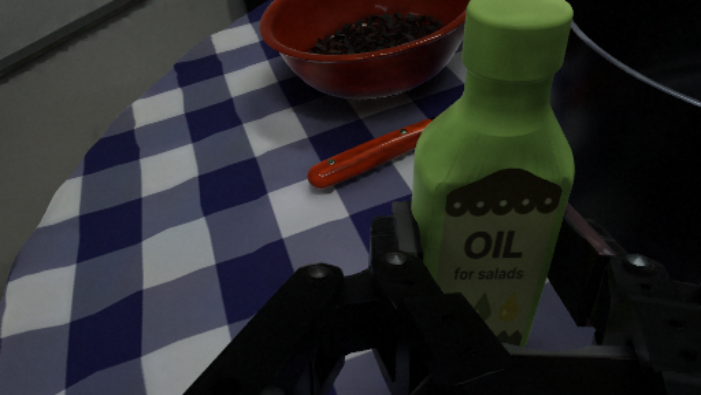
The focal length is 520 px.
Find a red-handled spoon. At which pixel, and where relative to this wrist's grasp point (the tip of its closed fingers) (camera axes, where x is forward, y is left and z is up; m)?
(347, 165), offset (0.149, 0.043, 0.029)

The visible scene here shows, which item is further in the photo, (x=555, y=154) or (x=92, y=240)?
(x=92, y=240)

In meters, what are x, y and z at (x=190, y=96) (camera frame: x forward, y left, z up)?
(0.440, 0.136, 0.086)

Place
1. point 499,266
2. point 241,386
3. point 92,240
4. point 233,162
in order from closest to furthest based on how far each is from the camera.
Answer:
point 241,386, point 499,266, point 92,240, point 233,162

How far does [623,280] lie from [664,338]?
1.14 inches

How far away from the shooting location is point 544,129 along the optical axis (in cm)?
12.7

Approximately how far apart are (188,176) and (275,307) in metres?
0.275

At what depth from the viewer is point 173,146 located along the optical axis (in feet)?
1.281

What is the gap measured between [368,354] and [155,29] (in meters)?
1.236

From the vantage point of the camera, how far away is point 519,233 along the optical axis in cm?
14.1

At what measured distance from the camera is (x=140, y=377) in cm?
25.0

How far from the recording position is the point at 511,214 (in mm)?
137

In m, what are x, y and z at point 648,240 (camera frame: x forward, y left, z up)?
(0.207, -0.119, -0.017)

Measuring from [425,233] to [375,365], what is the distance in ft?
0.365

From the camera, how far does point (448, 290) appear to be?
156 mm

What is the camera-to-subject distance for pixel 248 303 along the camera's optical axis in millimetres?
271

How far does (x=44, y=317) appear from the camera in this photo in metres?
0.289

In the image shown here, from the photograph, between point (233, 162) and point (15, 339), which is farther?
point (233, 162)
